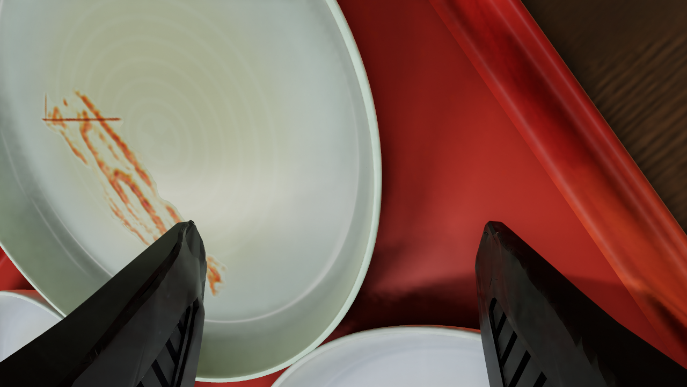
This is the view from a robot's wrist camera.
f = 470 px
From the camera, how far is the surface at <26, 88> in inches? 7.5 inches
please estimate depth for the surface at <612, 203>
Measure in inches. 4.4 inches
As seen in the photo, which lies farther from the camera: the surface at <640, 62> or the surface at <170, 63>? The surface at <170, 63>
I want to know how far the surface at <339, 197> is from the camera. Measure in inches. 6.0 inches
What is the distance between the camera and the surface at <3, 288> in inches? 11.0 inches
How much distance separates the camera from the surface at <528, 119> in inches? 4.9 inches
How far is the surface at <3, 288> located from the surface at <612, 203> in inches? 12.6 inches
